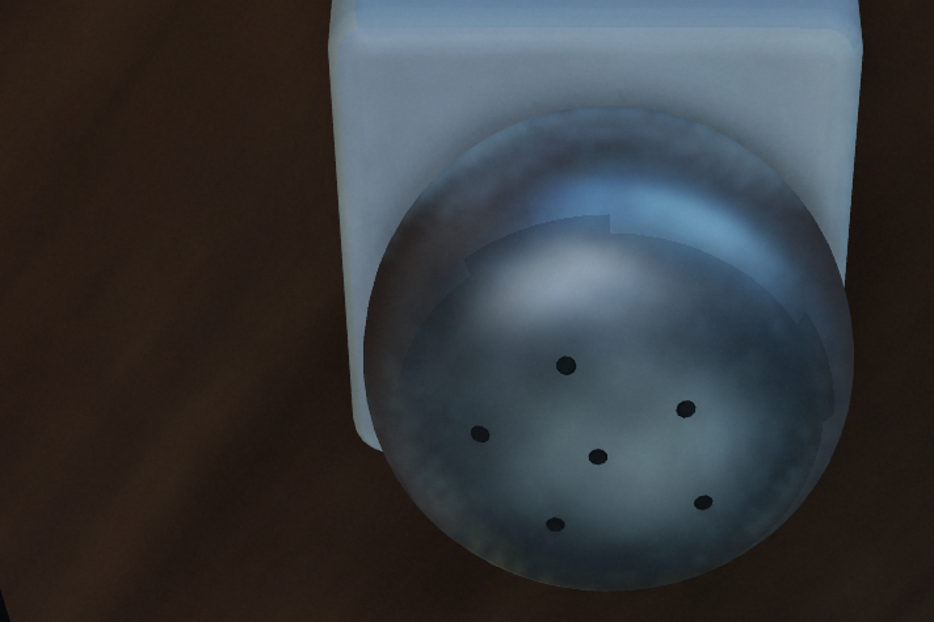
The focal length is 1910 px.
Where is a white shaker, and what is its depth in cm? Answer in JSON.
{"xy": [593, 293], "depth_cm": 8.9}
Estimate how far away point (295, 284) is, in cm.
17.4
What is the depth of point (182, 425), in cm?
18.1
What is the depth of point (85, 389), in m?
0.180
